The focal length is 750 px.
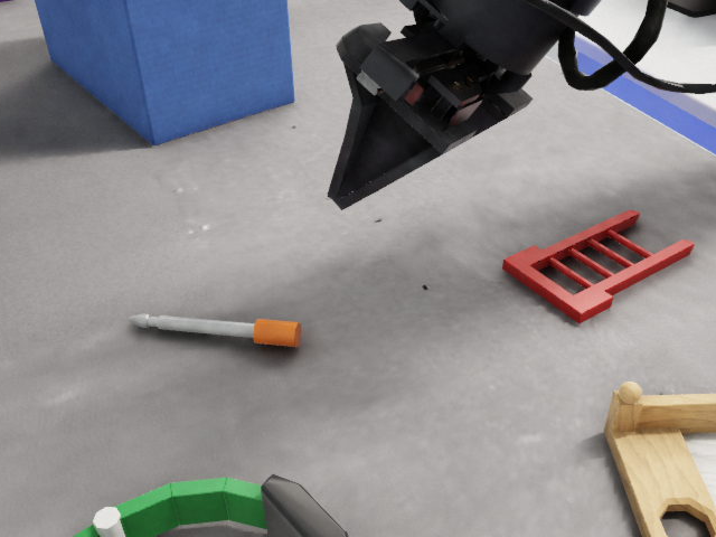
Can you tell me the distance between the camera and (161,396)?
13.86 inches

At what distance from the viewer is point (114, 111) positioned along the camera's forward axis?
1.952 ft

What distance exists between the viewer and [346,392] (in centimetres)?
35.2

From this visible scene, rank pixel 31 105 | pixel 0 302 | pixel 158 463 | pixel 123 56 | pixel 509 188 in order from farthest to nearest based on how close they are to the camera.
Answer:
pixel 31 105 → pixel 123 56 → pixel 509 188 → pixel 0 302 → pixel 158 463

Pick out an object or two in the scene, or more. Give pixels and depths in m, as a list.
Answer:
- ladder (584, 304): 0.387 m

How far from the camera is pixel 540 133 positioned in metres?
0.557

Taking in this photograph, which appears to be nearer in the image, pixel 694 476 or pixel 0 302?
pixel 694 476

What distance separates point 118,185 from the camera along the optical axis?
0.510m

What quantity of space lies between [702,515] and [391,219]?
246 millimetres

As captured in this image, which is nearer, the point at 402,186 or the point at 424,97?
the point at 424,97

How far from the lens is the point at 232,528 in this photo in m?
0.295

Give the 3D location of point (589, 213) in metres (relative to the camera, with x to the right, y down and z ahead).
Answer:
(0.144, -0.035, 0.470)

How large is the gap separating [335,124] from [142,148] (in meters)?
0.144

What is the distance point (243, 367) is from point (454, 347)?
0.343ft

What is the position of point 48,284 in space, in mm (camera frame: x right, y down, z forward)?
(-173, 9, 423)

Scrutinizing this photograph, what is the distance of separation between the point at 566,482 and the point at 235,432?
0.143 meters

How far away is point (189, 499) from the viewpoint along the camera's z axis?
278mm

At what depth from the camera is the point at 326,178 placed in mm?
511
